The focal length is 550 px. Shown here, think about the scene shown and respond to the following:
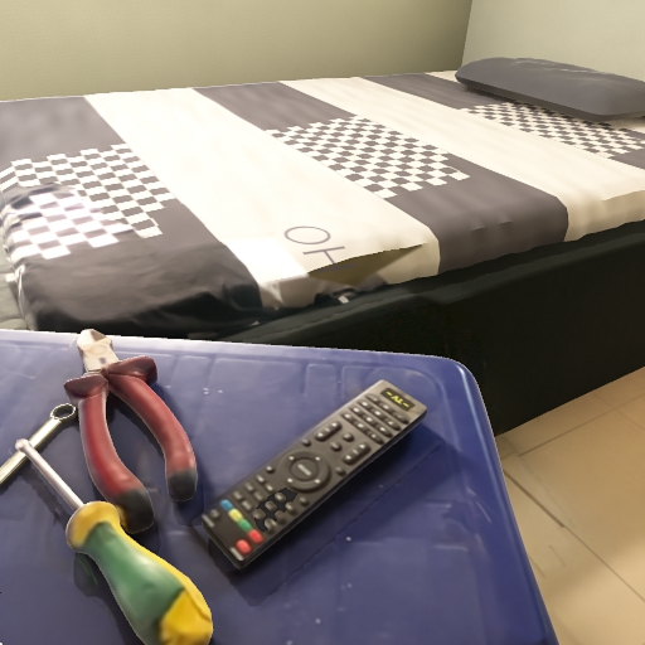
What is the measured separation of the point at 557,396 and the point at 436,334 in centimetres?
55.1

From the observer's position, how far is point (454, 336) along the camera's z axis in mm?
1015

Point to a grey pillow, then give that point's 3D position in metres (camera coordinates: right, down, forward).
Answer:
[601,110], at (0.854, -0.650, 1.681)

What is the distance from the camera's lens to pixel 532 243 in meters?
1.14

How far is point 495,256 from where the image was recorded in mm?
1101

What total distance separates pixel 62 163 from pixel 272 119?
0.64m

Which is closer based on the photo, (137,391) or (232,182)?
(137,391)

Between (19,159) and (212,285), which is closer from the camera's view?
(212,285)

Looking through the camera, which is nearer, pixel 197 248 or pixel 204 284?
pixel 204 284

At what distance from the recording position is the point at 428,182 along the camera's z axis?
123.2 cm

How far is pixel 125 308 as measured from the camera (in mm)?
778

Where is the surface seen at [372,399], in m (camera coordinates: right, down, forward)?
(0.035, 0.054, 0.384)

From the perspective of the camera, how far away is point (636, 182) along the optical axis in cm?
129.3

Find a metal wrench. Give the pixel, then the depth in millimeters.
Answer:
[35, 441], 355 millimeters

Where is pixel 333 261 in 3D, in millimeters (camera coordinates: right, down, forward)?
(18, -102, 917)

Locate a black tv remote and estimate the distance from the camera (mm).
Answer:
(277, 495), 314 mm

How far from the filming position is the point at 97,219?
3.355 feet

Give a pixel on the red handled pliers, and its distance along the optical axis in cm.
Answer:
[154, 412], 36.5 cm

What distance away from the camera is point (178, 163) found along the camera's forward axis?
1.30 meters

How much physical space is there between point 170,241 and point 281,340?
0.28m

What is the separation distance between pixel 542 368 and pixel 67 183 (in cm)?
112.4
